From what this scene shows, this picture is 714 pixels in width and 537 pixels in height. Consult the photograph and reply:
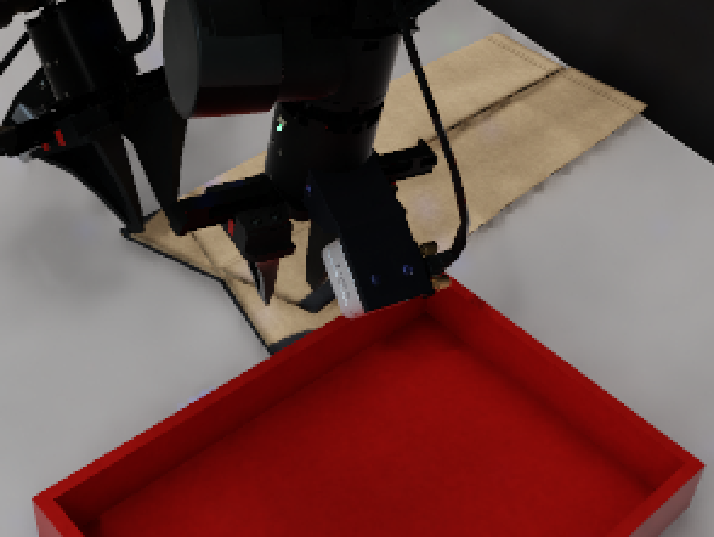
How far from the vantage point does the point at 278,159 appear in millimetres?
598

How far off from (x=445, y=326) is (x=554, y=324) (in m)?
0.076

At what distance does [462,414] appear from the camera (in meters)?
0.678

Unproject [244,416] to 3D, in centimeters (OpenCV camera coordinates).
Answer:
(-6.6, 8.6, 65.8)

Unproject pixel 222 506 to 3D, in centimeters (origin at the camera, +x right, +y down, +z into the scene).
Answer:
(-7.3, 13.0, 62.0)

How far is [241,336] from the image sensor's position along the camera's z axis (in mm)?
723

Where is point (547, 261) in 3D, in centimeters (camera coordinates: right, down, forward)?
(13.8, -0.5, 79.5)

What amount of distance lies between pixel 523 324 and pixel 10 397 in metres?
0.328

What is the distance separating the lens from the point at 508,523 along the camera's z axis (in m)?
0.621

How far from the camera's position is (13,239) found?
2.561 feet

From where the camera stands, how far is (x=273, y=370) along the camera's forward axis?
653 millimetres

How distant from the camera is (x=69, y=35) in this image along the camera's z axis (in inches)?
27.53

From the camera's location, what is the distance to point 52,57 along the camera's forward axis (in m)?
0.707

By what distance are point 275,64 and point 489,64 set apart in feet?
1.598

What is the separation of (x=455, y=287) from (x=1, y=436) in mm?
286

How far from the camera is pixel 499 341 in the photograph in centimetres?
69.6
